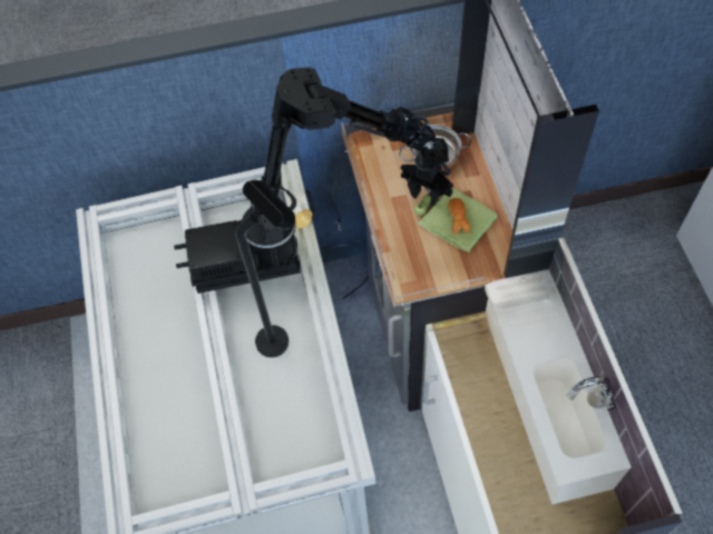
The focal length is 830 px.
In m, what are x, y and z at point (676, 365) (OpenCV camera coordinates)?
(0.770, 0.237, 1.985)

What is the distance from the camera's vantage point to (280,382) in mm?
1445

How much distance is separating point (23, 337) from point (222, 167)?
756 millimetres

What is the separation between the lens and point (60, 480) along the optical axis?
6.244 ft

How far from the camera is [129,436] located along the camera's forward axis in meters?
1.405

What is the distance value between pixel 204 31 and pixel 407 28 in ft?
1.233

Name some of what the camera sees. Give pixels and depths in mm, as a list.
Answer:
- green cloth [441, 227]: 1533 mm
- cupboard door [457, 460]: 1558 mm

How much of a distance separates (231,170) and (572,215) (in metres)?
0.956

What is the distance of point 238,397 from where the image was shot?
143.3 centimetres

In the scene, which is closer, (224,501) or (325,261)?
(224,501)

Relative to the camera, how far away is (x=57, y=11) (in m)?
2.717

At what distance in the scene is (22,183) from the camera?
5.489 feet

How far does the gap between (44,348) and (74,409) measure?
7.71 inches

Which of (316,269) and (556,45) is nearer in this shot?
(316,269)

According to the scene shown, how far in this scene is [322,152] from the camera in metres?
1.806

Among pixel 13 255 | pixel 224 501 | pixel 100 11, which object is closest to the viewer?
pixel 224 501

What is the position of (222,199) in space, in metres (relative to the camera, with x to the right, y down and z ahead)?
(-0.266, -0.133, 1.635)

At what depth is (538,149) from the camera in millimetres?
1174
